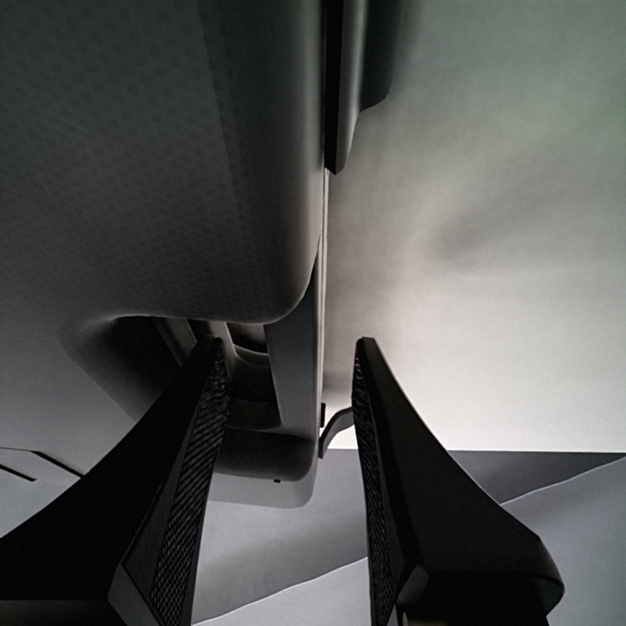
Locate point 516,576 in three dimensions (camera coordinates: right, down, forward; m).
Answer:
(0.028, 0.036, 0.063)

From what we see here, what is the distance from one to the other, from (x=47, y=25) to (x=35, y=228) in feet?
0.101

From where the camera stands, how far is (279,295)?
0.072m

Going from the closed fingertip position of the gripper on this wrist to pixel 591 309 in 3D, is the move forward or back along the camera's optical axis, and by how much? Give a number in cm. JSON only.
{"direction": "forward", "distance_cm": 2.2}

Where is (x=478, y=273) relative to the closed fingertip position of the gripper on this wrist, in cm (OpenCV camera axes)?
(6.0, -2.9, 1.2)

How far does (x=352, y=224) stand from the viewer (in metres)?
0.131

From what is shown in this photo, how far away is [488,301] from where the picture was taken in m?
0.157

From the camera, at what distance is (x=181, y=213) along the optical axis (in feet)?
0.184

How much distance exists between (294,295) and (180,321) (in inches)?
2.38

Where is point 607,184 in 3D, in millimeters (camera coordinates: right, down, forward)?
(72, -31, 110)

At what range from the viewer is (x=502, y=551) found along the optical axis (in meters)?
0.066

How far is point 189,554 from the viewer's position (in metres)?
0.100

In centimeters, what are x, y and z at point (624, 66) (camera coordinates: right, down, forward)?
(5.9, -4.7, 8.6)

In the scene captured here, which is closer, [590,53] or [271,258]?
[271,258]

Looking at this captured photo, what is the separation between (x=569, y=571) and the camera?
436 millimetres

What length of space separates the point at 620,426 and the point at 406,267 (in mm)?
184

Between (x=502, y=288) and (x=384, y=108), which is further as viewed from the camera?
(x=502, y=288)

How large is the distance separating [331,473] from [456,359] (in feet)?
1.585

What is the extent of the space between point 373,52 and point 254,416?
14.3 centimetres

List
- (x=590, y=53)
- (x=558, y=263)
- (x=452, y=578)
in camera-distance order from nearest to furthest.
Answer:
(x=452, y=578), (x=590, y=53), (x=558, y=263)

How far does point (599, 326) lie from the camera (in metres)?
0.163

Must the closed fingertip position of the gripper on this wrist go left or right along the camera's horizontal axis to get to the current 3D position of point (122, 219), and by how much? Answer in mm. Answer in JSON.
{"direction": "left", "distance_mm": 18}

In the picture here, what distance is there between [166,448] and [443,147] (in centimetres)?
9.0

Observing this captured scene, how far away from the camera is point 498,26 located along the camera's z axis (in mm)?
83

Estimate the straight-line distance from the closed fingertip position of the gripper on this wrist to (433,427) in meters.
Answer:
0.173

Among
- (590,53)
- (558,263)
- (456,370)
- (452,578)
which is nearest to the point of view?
(452,578)

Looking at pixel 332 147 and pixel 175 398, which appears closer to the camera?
pixel 332 147
